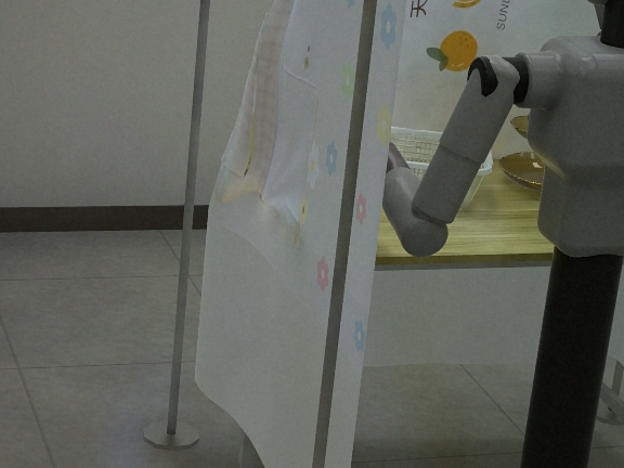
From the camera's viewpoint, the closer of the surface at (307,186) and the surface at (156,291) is the surface at (307,186).
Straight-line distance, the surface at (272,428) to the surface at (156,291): 1.5 m.
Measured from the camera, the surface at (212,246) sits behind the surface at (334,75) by 0.6 m.
